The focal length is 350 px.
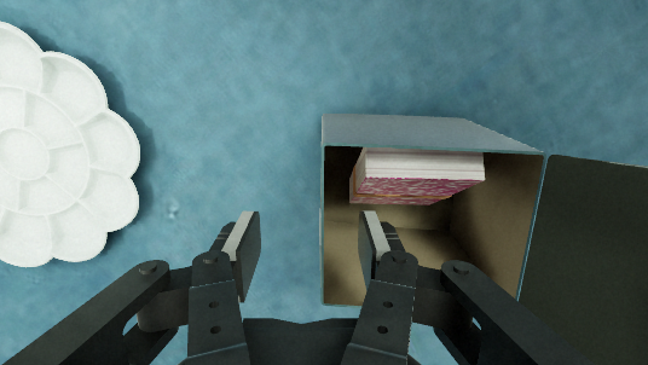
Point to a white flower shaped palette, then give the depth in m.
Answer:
(53, 197), 0.267 m

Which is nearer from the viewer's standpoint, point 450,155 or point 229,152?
point 450,155

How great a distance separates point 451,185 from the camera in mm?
187

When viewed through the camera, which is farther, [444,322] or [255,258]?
[255,258]

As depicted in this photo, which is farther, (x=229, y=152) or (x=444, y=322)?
(x=229, y=152)

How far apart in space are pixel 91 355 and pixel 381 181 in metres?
0.136

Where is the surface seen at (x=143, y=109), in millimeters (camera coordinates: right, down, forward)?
(-128, -52, 247)

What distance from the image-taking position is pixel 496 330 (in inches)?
3.55

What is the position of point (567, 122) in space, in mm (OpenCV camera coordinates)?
(173, -43, 253)

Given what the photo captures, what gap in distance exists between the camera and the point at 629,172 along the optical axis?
0.134 meters

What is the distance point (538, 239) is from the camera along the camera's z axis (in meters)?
0.168

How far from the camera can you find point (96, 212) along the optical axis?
0.875ft

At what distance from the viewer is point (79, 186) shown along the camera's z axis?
0.867 feet

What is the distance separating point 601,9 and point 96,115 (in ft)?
1.120

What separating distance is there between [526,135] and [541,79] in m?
0.040

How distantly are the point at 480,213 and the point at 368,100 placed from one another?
0.343 feet

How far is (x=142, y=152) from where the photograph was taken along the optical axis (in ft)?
0.844

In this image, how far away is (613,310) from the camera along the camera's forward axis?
0.148m
